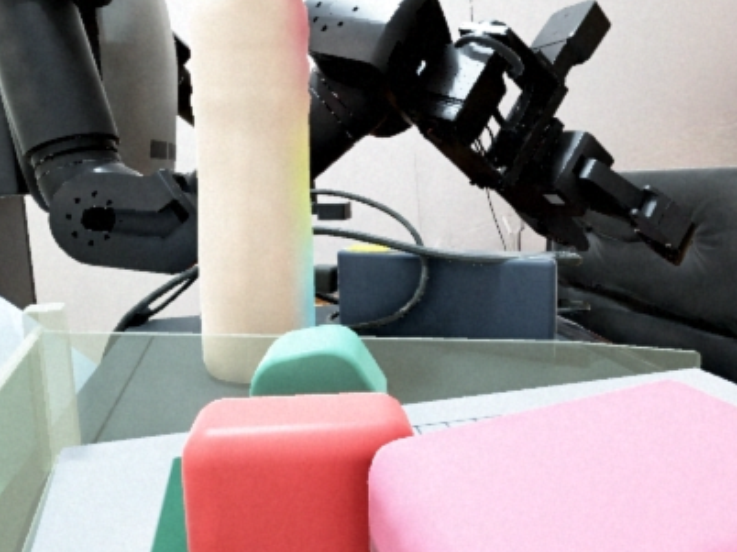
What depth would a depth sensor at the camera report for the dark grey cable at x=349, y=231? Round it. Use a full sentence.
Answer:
The dark grey cable at x=349, y=231 has a depth from the camera of 31cm.
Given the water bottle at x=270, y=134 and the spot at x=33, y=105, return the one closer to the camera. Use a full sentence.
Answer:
Of the water bottle at x=270, y=134 and the spot at x=33, y=105, nearest the camera position is the water bottle at x=270, y=134.
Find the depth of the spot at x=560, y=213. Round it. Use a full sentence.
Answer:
The picture puts the spot at x=560, y=213 at a depth of 44cm.
